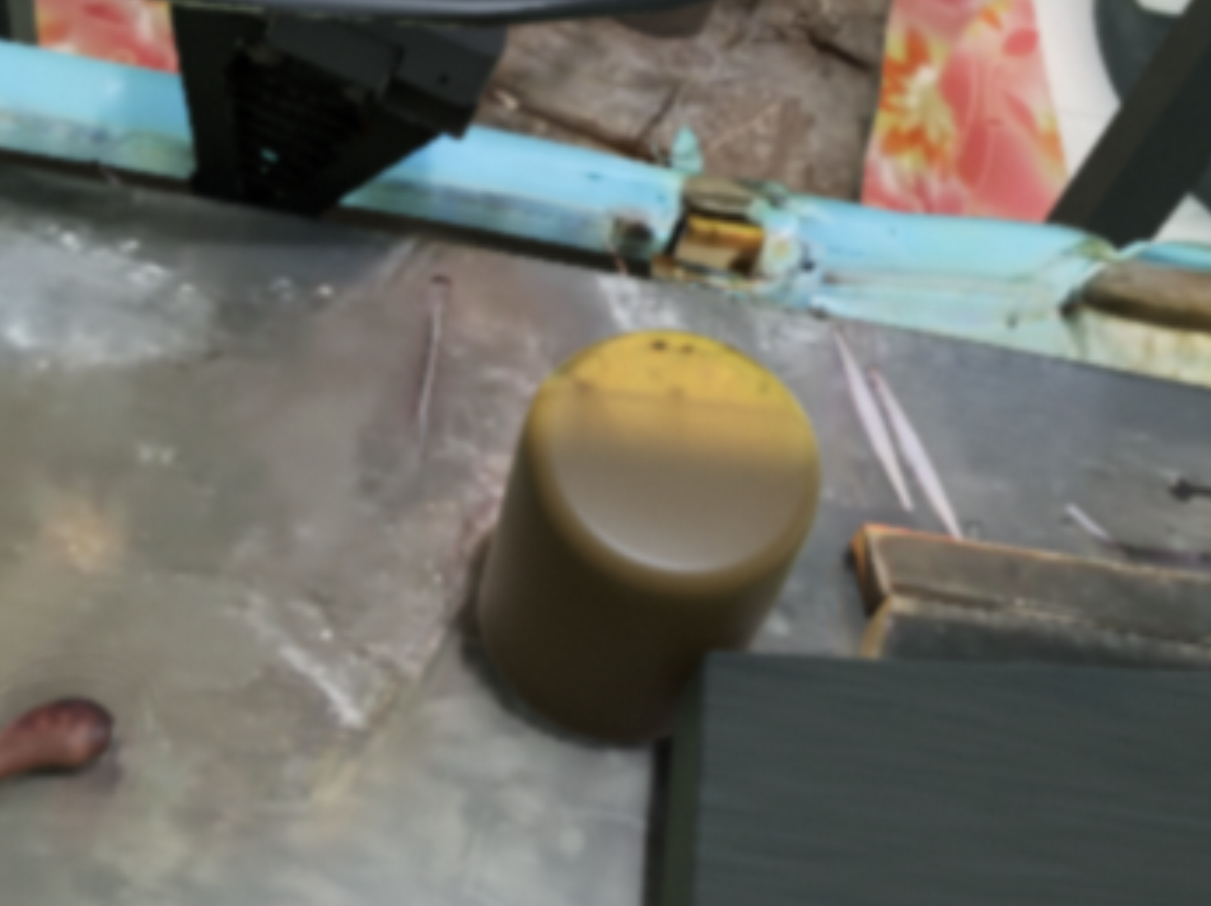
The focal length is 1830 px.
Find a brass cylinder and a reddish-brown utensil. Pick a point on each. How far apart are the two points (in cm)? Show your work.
Brass cylinder: pixel (624, 470), depth ≈ 32.5 cm
Reddish-brown utensil: pixel (82, 722), depth ≈ 35.1 cm
Gap in the image plane ≈ 11.5 cm
Depth gap = 35.1 - 32.5 = 2.6 cm
Total distance = √(gap in the image plane² + depth gap²) = √(11.5² + 2.6²) = 11.8 cm
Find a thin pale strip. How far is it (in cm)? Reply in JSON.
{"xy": [880, 449], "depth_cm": 42.7}
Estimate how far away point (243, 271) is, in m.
0.416
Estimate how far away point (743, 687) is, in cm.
34.0
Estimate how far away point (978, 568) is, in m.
0.398
